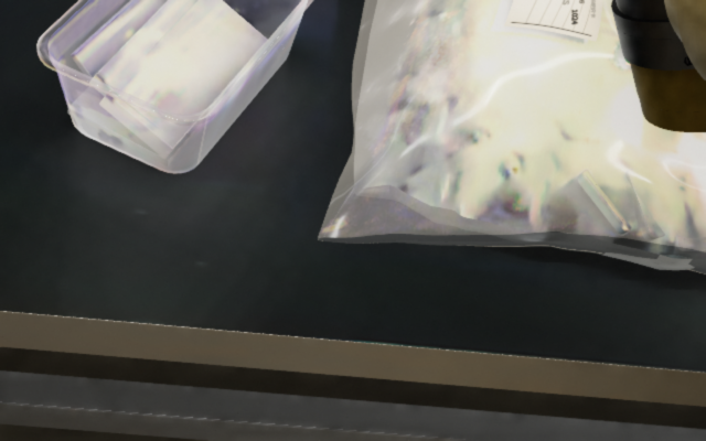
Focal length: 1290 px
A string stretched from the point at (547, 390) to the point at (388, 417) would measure 62cm.
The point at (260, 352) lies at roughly 70cm from the camera.
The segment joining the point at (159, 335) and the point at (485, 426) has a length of 71cm.
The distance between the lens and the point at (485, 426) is 134cm.
